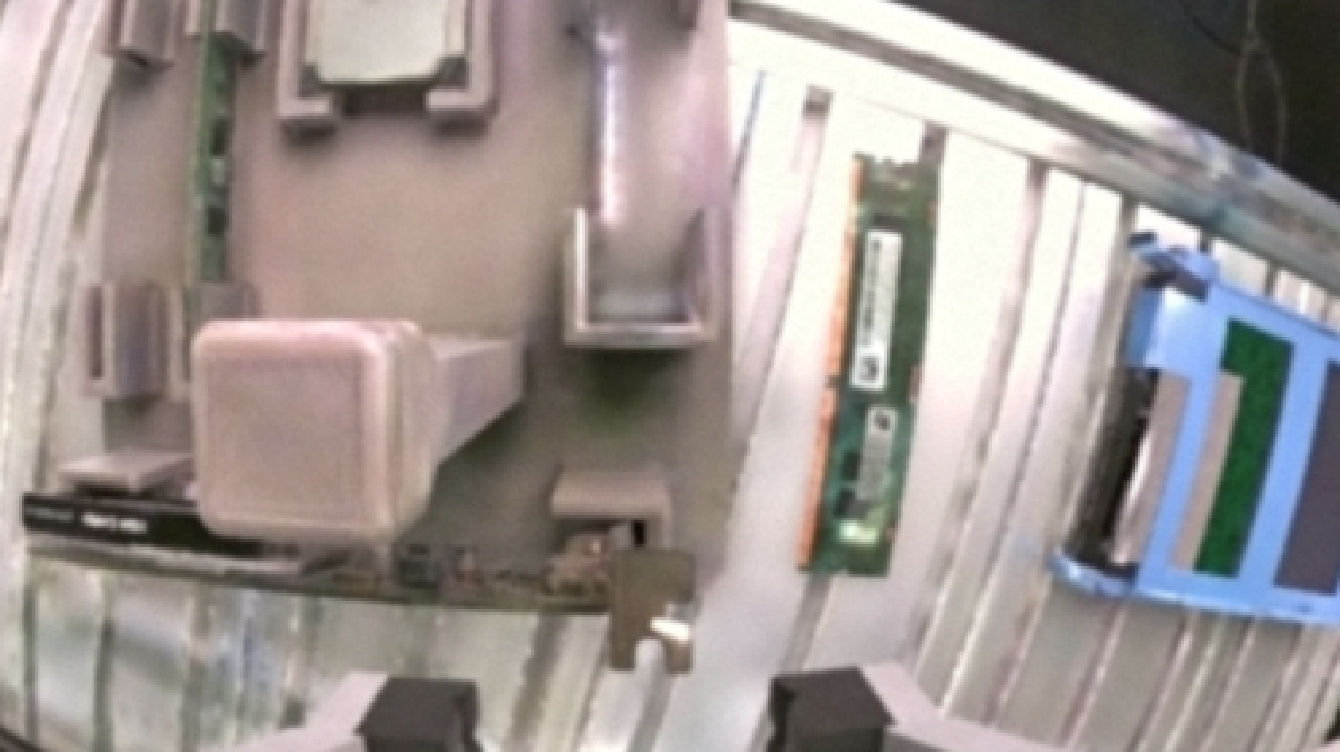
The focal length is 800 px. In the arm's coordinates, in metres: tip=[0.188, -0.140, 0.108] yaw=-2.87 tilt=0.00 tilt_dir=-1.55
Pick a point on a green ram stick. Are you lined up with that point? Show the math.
Green ram stick: at (217, 92)
Going straight down, the gripper lands at: (623, 637)
Offset right in the picture ≈ -0.120 m
Offset up in the picture ≈ 0.118 m
Picture right, in the arm's axes = (cos(yaw), sin(yaw)) = (cos(-2.87), sin(-2.87)) = (-0.963, -0.268)
Picture up, in the arm's axes = (-sin(yaw), cos(yaw)) = (0.268, -0.963)
Move = offset right × picture right + offset up × picture up = -0.120 × (-0.963, -0.268) + 0.118 × (0.268, -0.963) = (0.147, -0.081) m
Goal = tip + move = (0.188, -0.140) + (0.147, -0.081) = (0.335, -0.221) m
Distance to move = √(0.147² + (-0.081)²) = 0.168 m
Lined up (within 0.02 m)? 0.168 ≥ 0.02, so no
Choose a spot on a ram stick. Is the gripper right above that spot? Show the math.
Ram stick: at (866, 343)
Going straight down, the gripper lands at: (623, 637)
Offset right in the picture ≈ 0.076 m
Offset up in the picture ≈ 0.038 m
Picture right, in the arm's axes = (cos(yaw), sin(yaw)) = (cos(-2.87), sin(-2.87)) = (-0.963, -0.268)
Picture up, in the arm's axes = (-sin(yaw), cos(yaw)) = (0.268, -0.963)
Move = offset right × picture right + offset up × picture up = 0.076 × (-0.963, -0.268) + 0.038 × (0.268, -0.963) = (-0.063, -0.057) m
Goal = tip + move = (0.188, -0.140) + (-0.063, -0.057) = (0.125, -0.197) m
Distance to move = √((-0.063)² + (-0.057)²) = 0.085 m
Lined up (within 0.02 m)? 0.085 ≥ 0.02, so no
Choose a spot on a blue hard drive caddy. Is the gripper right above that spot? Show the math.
Blue hard drive caddy: at (1260, 508)
Going straight down, the gripper lands at: (623, 637)
Offset right in the picture ≈ 0.229 m
Offset up in the picture ≈ -0.023 m (measured parallel to the ground, though from here the point appears above the landing spot)
Picture right, in the arm's axes = (cos(yaw), sin(yaw)) = (cos(-2.87), sin(-2.87)) = (-0.963, -0.268)
Picture up, in the arm's axes = (-sin(yaw), cos(yaw)) = (0.268, -0.963)
Move = offset right × picture right + offset up × picture up = 0.229 × (-0.963, -0.268) + (-0.023) × (0.268, -0.963) = (-0.227, -0.039) m
Goal = tip + move = (0.188, -0.140) + (-0.227, -0.039) = (-0.039, -0.179) m
Distance to move = √((-0.227)² + (-0.039)²) = 0.230 m
Lined up (within 0.02 m)? 0.230 ≥ 0.02, so no
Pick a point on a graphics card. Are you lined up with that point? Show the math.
Graphics card: at (184, 535)
Going straight down, the gripper lands at: (623, 637)
Offset right in the picture ≈ -0.098 m
Offset up in the picture ≈ 0.001 m
Picture right, in the arm's axes = (cos(yaw), sin(yaw)) = (cos(-2.87), sin(-2.87)) = (-0.963, -0.268)
Picture up, in the arm's axes = (-sin(yaw), cos(yaw)) = (0.268, -0.963)
Move = offset right × picture right + offset up × picture up = -0.098 × (-0.963, -0.268) + 0.001 × (0.268, -0.963) = (0.095, 0.025) m
Goal = tip + move = (0.188, -0.140) + (0.095, 0.025) = (0.283, -0.115) m
Distance to move = √(0.095² + 0.025²) = 0.098 m
Lined up (within 0.02 m)? 0.098 ≥ 0.02, so no
